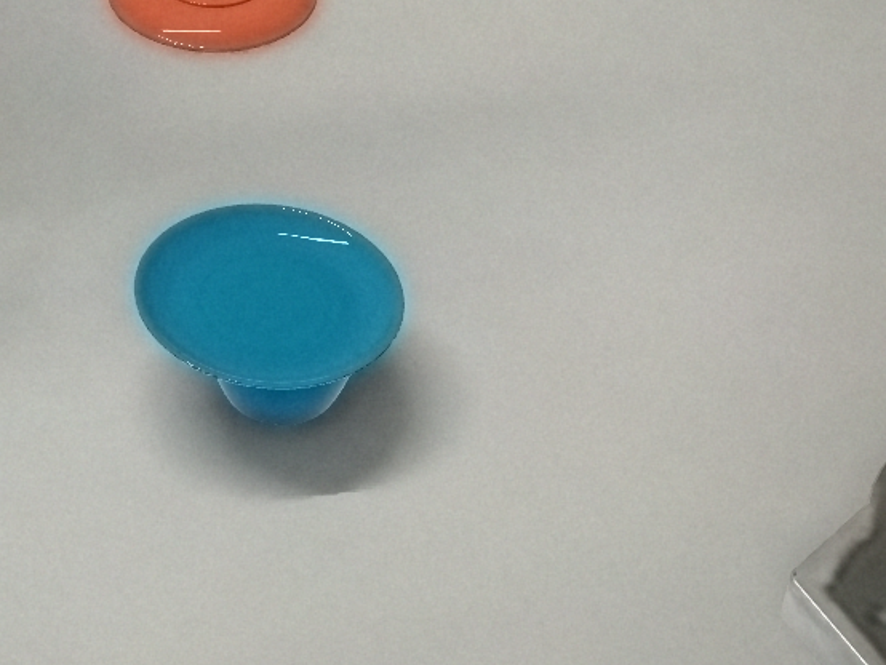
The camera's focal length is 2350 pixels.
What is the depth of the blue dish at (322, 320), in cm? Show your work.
True size ≈ 9.9 cm
Opposite edges: (134, 295), (404, 295)
Apparent size = 404 − 134 = 270 px
Distance = focal length × true size ÷ apparent size = 2350 × 9.9 ÷ 270 = 86.2 cm
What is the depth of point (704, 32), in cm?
107.4
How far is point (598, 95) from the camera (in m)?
1.035
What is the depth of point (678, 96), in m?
1.036
